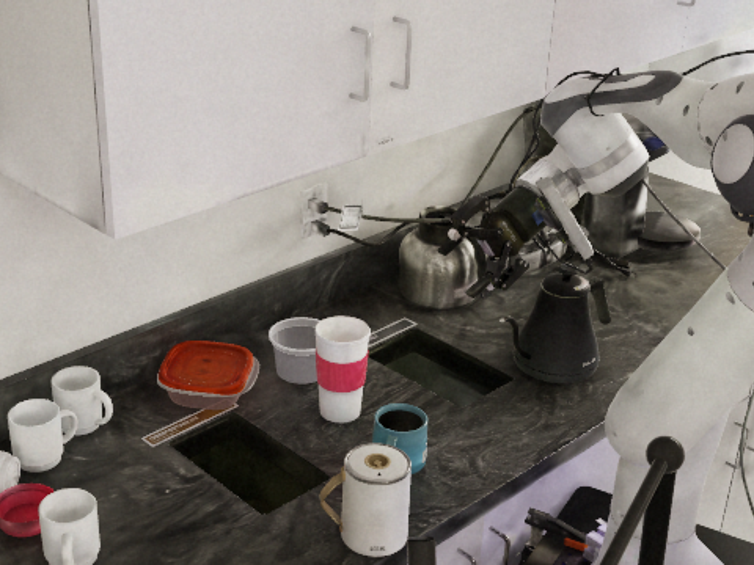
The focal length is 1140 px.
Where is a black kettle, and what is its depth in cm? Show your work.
Position in the image: (556, 341)
Edges: (540, 286), (557, 382)
Span in the image = sqrt((557 - 540)^2 + (382 - 286)^2) = 97 px
True span: about 17.1 cm
Depth = focal length * true span / span in the image = 1140 * 17.1 / 97 = 201.0 cm
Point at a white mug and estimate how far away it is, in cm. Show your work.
Position in the image: (40, 415)
Edges: (42, 398), (42, 470)
Span in the image = 470 - 398 = 72 px
True span: about 11.2 cm
Depth = focal length * true span / span in the image = 1140 * 11.2 / 72 = 177.3 cm
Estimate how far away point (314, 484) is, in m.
1.804
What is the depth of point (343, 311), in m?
2.238
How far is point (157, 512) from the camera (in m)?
1.687
